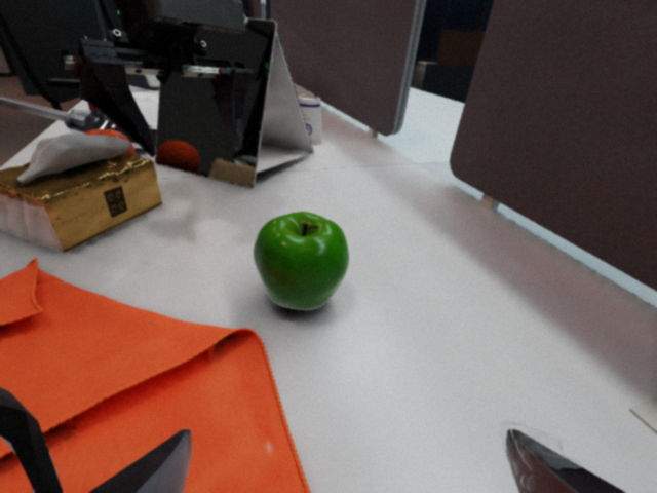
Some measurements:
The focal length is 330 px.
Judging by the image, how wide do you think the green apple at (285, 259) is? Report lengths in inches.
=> 3.0
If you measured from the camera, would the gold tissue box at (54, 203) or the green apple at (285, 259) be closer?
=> green apple
